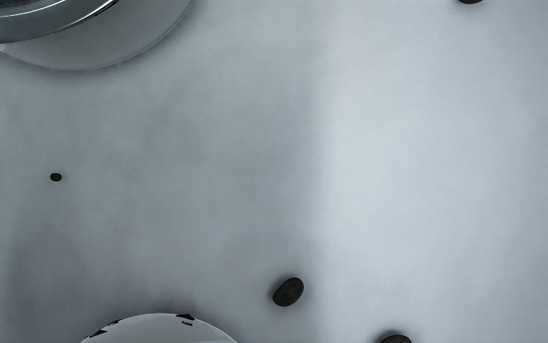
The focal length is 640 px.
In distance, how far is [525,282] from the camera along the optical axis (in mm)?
217

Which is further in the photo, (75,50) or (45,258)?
(45,258)

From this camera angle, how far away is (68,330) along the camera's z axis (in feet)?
0.707

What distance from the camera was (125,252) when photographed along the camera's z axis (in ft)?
0.707

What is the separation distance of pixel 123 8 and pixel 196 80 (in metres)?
0.054

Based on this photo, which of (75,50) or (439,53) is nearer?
(75,50)

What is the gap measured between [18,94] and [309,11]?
0.335 feet

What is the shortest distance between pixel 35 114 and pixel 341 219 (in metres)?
0.109

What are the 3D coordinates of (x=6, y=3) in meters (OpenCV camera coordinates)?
(-0.063, -0.040, 0.150)

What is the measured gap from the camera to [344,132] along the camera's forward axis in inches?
8.51

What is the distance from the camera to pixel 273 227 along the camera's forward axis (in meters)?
0.216

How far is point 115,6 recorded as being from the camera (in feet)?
0.528

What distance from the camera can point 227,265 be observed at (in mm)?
216

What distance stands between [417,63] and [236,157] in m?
0.069

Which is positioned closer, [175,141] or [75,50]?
[75,50]

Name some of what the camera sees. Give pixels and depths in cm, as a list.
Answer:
- coffee bean [295,290]: 21.1 cm

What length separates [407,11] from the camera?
0.710ft

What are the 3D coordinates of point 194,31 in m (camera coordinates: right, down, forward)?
(-0.027, -0.047, 0.216)
